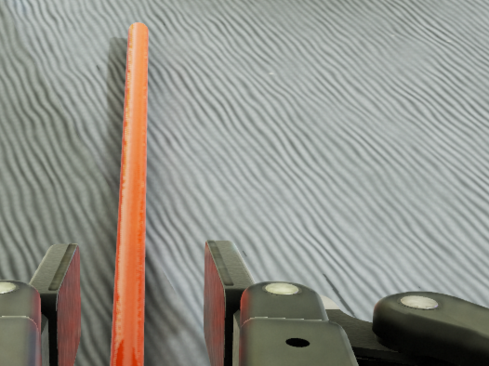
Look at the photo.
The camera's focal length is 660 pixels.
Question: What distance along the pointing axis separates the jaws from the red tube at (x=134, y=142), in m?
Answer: Approx. 0.05 m

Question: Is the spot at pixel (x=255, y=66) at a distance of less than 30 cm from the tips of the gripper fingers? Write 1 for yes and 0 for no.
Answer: 1

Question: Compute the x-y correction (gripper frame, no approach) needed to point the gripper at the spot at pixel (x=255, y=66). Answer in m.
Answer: Right by 0.04 m / up by 0.05 m

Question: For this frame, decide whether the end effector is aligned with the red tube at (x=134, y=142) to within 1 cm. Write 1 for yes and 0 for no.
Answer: 0

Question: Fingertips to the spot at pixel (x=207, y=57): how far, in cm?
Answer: Approx. 12 cm

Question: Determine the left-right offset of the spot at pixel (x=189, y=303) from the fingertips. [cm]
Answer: Right by 1 cm

